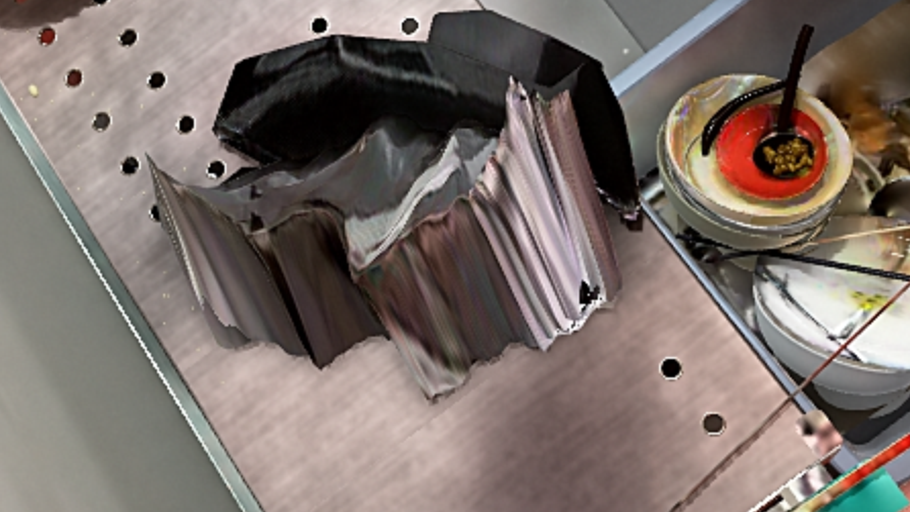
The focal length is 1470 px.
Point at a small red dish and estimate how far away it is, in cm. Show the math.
Pixel: (743, 133)
Opposite edges: (716, 151), (827, 151)
Apparent size = 827 - 716 = 111 px
Real size: about 10.1 cm
Distance from the camera = focal length * real size / apparent size = 1470 * 10.1 / 111 = 133.8 cm
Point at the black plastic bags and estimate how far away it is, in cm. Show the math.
Pixel: (398, 213)
Opposite edges: (179, 261), (634, 161)
Apparent size = sqrt((634 - 179)^2 + (261 - 161)^2) = 466 px
Real size: about 26.8 cm
Distance from the camera = focal length * real size / apparent size = 1470 * 26.8 / 466 = 84.5 cm
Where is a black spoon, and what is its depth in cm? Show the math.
Pixel: (782, 149)
Opposite edges: (753, 154), (814, 154)
Apparent size = 814 - 753 = 61 px
Real size: about 5.5 cm
Distance from the camera = focal length * real size / apparent size = 1470 * 5.5 / 61 = 132.5 cm
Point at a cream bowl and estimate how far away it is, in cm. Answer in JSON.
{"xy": [696, 107], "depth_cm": 139.2}
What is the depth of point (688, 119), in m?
1.39
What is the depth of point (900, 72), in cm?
144.6
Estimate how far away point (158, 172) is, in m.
0.85
